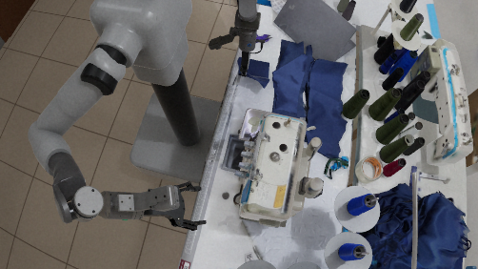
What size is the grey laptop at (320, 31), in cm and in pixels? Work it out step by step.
Actual size ~ 34.9 cm
Endpoints: (285, 2), (346, 53)
Size in pixels = sqrt((346 - 285)**2 + (53 - 2)**2) = 80 px
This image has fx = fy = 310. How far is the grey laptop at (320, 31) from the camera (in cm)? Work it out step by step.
Depth = focal length * actual size / size in pixels = 310 * 34.9 / 80 = 135.2 cm
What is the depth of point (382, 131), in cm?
106.2
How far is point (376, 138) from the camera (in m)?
1.098
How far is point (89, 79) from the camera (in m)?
0.586
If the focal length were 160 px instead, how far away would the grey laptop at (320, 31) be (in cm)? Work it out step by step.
Depth = focal length * actual size / size in pixels = 160 * 34.9 / 80 = 69.8 cm
